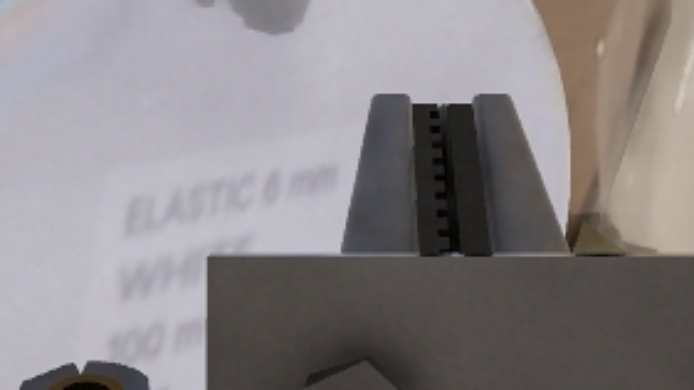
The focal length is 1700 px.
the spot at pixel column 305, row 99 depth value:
23 cm.
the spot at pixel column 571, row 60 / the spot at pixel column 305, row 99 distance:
12 cm.
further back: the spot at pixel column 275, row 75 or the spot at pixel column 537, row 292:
The spot at pixel column 275, row 75.
